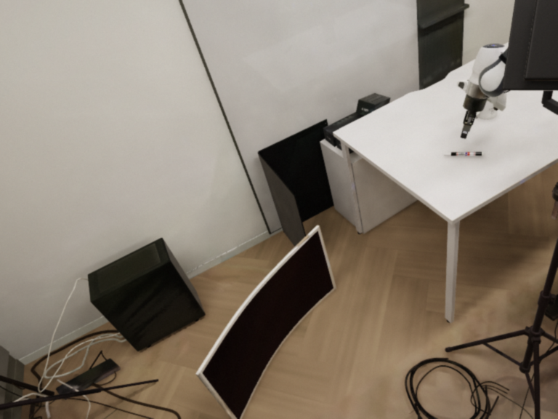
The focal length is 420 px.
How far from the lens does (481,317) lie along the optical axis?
1943mm

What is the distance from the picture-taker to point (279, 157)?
2338 millimetres

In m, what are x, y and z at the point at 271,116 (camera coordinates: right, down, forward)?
(-0.040, -0.491, 2.211)

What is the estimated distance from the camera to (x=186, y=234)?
240.1 centimetres

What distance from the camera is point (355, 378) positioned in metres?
1.883

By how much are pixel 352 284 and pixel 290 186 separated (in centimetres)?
67.7

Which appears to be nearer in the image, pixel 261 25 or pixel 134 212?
pixel 261 25

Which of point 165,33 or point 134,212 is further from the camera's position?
point 134,212

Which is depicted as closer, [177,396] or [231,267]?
[177,396]

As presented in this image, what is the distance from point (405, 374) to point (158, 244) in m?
1.330

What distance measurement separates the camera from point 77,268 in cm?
222.4

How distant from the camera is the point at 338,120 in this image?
234.0 cm

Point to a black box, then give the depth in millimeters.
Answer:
(141, 310), 2112 millimeters

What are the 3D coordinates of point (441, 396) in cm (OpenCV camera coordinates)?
(67.8, 77.8, 174.0)

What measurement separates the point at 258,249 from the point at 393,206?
34.30 inches

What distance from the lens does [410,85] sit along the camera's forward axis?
8.152 feet

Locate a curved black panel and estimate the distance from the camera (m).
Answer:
[233, 351], 1.733 m

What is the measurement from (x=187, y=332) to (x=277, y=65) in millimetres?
1499

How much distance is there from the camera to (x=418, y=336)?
1952mm
